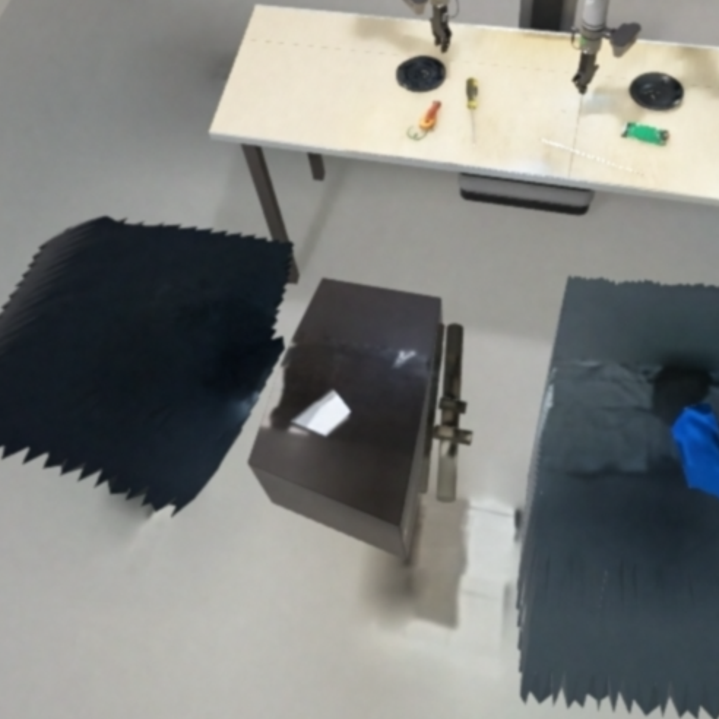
The black smooth round cap seen at (667, 86) — depth? Answer: Roughly 2.1 m
What's the z-distance of the black ribbed round cap seen at (415, 78) from the camera? Answer: Roughly 2.2 m
Camera-to-point (670, 105) range? Answer: Roughly 2.1 m
Along the viewing direction, how far away is point (443, 79)? Answer: Roughly 2.2 m
